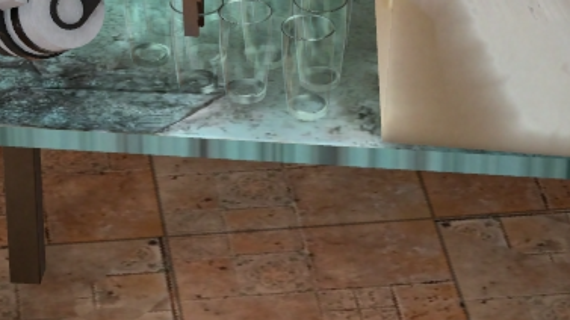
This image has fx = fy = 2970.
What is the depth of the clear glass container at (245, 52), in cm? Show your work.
True size ≈ 5.6 cm
Edges: (220, 52), (270, 52)
Apparent size = 270 - 220 = 50 px
Depth = focal length · true size / apparent size = 2970 · 5.6 / 50 = 332.6 cm
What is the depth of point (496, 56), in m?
3.178
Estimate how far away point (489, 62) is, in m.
3.184
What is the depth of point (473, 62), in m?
3.188
